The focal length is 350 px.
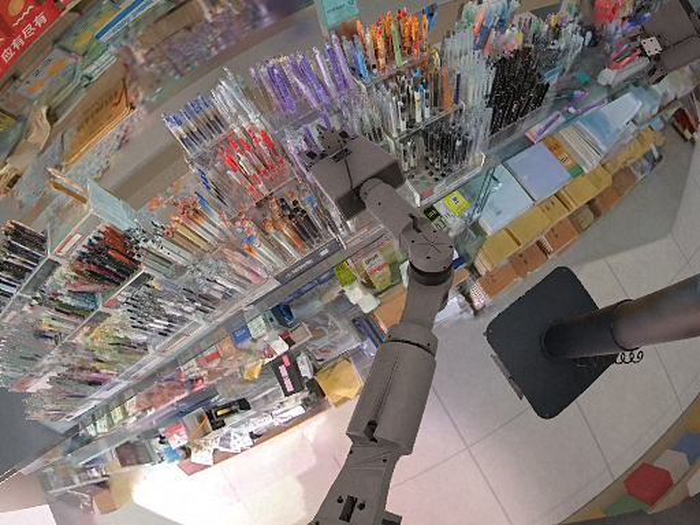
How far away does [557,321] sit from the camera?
130.9 cm

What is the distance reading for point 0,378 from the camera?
52.9 cm

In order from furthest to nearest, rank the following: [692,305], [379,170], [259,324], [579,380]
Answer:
1. [579,380]
2. [259,324]
3. [692,305]
4. [379,170]

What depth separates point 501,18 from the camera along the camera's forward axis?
573 millimetres

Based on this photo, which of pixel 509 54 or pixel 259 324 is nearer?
pixel 509 54

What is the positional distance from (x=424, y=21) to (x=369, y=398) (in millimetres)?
591

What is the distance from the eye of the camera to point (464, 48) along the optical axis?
1.974ft

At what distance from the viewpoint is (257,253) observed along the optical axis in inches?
24.63

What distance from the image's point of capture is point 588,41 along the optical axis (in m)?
0.725

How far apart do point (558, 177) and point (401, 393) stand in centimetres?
107.9

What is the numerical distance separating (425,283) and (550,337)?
3.903 ft

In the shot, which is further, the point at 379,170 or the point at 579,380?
the point at 579,380

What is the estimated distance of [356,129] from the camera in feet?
1.865

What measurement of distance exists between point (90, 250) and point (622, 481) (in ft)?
7.270

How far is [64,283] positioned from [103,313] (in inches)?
4.16

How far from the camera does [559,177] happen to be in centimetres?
100.9

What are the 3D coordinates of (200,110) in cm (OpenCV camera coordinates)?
(-24.3, -24.7, 49.0)

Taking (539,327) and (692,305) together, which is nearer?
(692,305)

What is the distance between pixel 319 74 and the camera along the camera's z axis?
534mm

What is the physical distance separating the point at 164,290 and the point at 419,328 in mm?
553

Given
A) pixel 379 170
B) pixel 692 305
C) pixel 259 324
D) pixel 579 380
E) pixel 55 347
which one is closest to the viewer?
pixel 379 170

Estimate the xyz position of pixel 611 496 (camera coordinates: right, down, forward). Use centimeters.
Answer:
(128.6, 115.1, 108.1)

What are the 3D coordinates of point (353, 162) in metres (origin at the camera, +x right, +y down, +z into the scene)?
(0.004, -0.131, 0.441)
